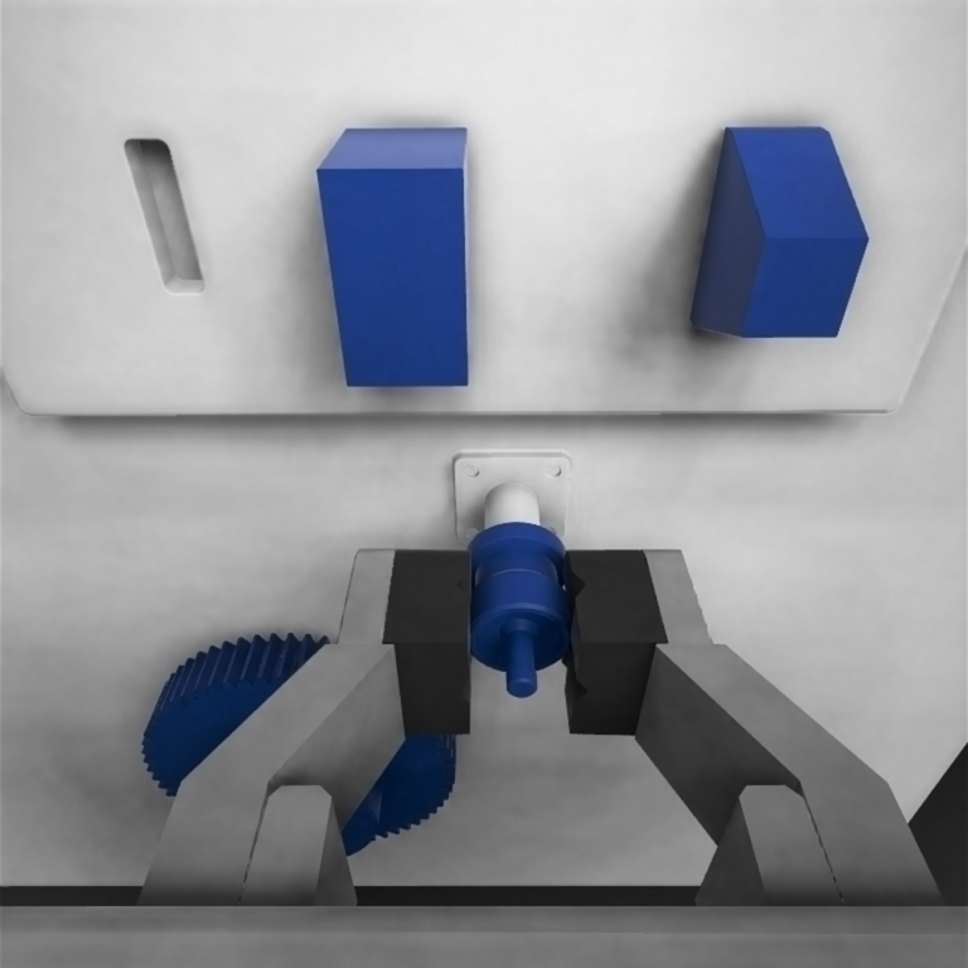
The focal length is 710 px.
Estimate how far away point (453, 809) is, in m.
0.173
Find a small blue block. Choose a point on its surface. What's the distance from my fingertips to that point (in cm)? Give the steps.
Where the fingertips would meet: at (516, 576), depth ~ 9.8 cm
Small blue block: at (765, 271), depth ~ 6.4 cm
Ahead = object depth - fingertip depth = 6.4 - 9.8 = -3.4 cm
Right of the fingertips ~ 2.1 cm
Down from the fingertips ~ -3.2 cm
Total distance = sqrt(ahead**2 + right**2 + down**2) = sqrt((-3.4)**2 + 2.1**2 + (-3.2)**2) = 5.1 cm
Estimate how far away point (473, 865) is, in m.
0.191
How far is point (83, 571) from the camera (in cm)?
12.3
